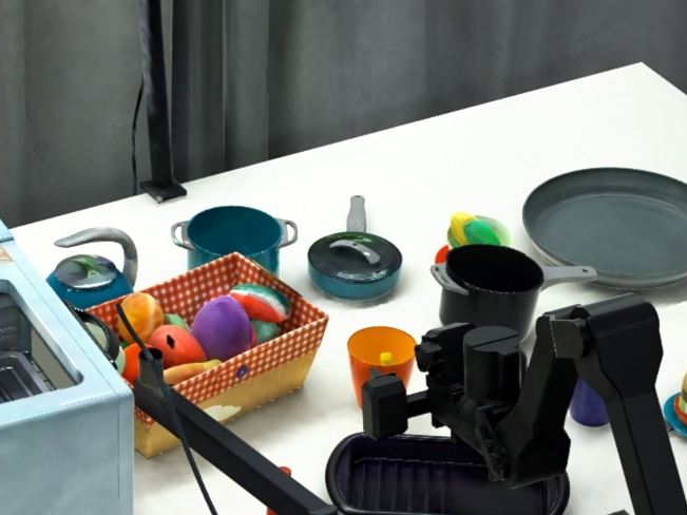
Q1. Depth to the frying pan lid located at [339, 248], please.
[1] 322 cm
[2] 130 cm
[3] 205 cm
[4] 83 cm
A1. 1

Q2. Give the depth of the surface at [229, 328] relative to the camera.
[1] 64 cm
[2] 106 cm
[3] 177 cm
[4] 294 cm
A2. 4

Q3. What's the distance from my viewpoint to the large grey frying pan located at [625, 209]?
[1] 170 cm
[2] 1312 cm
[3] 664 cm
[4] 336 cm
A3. 4

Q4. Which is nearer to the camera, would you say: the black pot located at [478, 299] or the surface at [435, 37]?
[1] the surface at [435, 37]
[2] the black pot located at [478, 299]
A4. 2

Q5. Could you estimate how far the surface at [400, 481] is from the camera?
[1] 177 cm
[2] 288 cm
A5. 2

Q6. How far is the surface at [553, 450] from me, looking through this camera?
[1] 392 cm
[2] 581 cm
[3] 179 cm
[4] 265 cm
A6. 4

